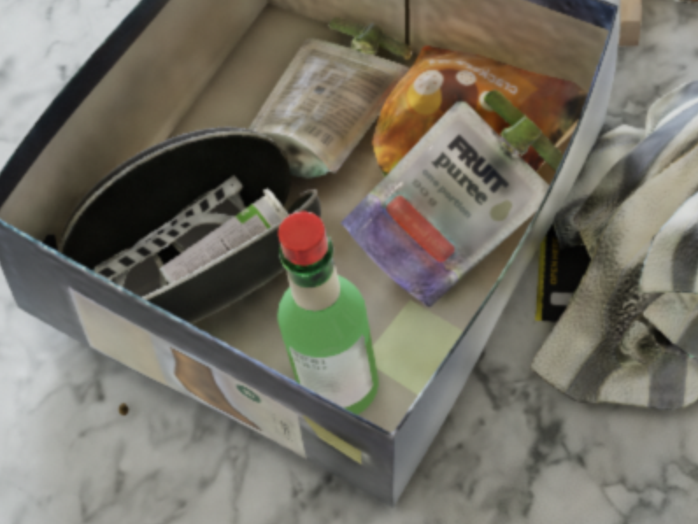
Range to point (x=413, y=142) (inches)? Leave out the unit. 30.1
Find the depth of point (x=484, y=428). Report lengths in inches. Leave out the unit. 29.0
What is the direct line distance between point (x=484, y=428) and the packet at pixel (x=425, y=218) (inches)? Leave out the unit. 5.1
I'd like to know which is nearer the camera: point (x=384, y=439) or point (x=146, y=453). point (x=384, y=439)
